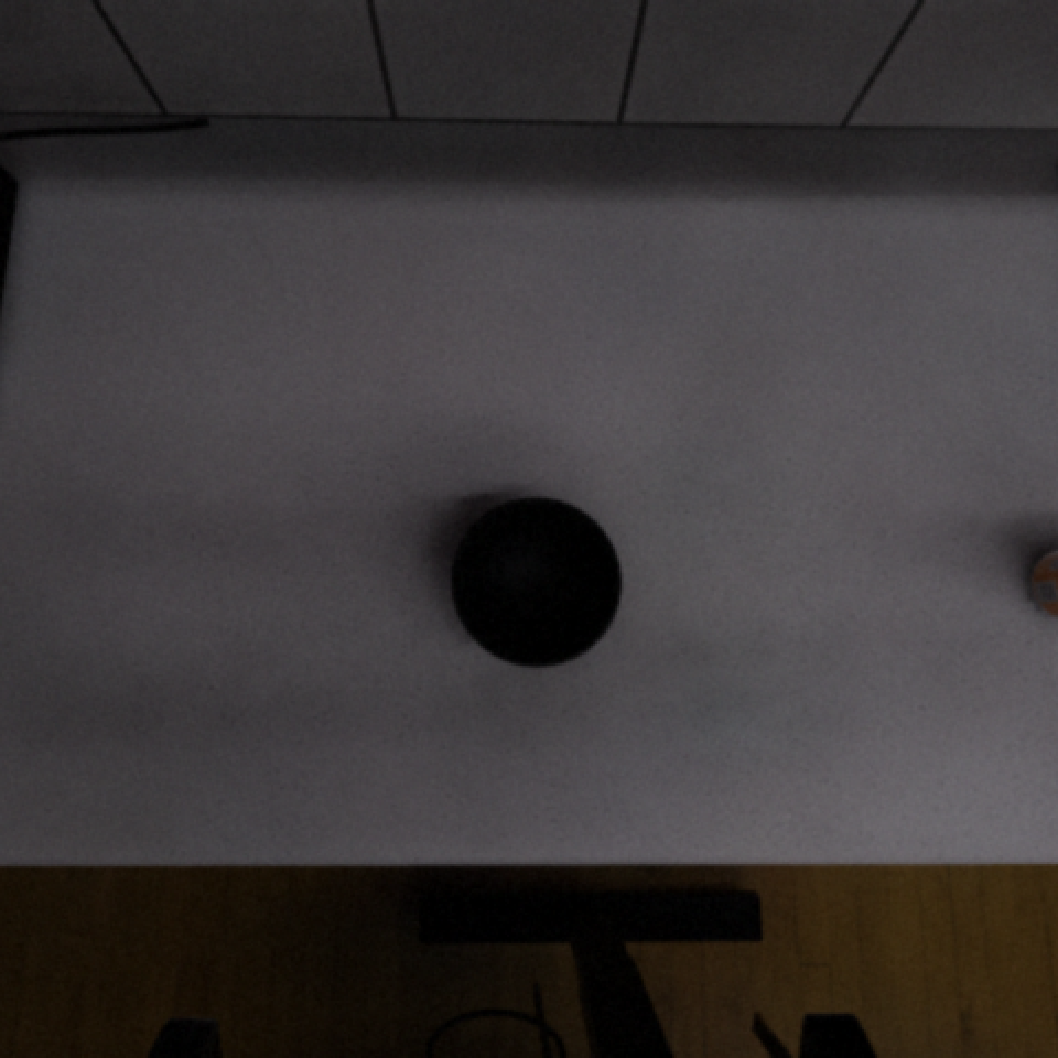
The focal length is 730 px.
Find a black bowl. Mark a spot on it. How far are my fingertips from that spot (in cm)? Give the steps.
Where the fingertips would meet: pixel (514, 991), depth ≈ 12.0 cm
Black bowl: pixel (532, 576), depth ≈ 57.9 cm
Forward = object depth - fingertip depth = 57.9 - 12.0 = 45.9 cm
Right of the fingertips ≈ 1.1 cm
Down from the fingertips ≈ -3.9 cm
Distance = √(forward² + right² + down²) = √(45.9² + 1.1² + (-3.9)²) = 46.1 cm
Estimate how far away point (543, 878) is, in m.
1.358
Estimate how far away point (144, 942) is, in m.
1.326
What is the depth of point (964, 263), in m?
0.642
